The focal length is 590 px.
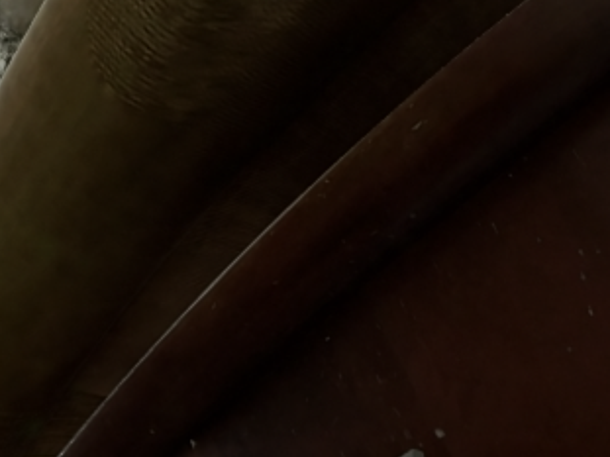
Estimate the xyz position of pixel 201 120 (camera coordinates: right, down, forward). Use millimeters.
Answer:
(-69, -71, 382)

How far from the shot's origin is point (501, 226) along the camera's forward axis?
192 millimetres

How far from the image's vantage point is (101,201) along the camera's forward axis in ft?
1.317

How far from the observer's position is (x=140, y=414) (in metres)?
0.259

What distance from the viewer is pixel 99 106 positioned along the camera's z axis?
0.366m

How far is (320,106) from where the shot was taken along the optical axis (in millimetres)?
493

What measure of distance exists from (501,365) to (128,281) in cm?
36.9

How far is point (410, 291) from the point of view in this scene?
20.8 cm

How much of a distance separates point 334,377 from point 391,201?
7.1 centimetres

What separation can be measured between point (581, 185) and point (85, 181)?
322mm

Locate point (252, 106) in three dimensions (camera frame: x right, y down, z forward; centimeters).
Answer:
(-3.7, -8.2, 39.4)

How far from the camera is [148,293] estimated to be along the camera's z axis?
1.879 ft

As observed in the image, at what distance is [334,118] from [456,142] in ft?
1.081

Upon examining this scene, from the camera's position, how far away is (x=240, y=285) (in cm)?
22.9

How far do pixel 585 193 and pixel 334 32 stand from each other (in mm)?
247

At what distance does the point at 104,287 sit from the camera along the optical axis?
46.4 cm

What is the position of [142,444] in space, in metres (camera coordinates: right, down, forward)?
(-0.081, 0.099, 0.263)
